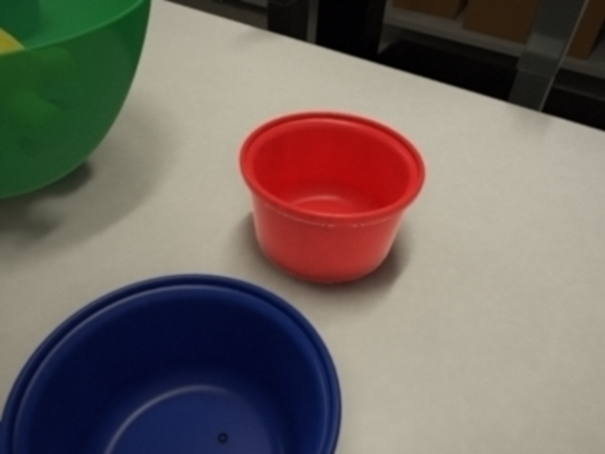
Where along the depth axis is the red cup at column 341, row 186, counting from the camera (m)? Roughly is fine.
Roughly 0.24 m from the viewpoint.

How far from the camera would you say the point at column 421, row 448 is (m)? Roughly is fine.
I'd say 0.16 m.

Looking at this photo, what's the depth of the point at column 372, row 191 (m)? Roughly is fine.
It's roughly 0.23 m from the lens.

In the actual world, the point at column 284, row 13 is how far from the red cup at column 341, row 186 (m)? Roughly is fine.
About 0.20 m, straight-line.

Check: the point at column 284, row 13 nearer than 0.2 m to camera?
no

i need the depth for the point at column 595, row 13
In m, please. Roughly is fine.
About 1.66 m.

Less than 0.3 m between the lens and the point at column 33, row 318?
yes

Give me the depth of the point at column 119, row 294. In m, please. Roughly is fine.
It's about 0.14 m away.

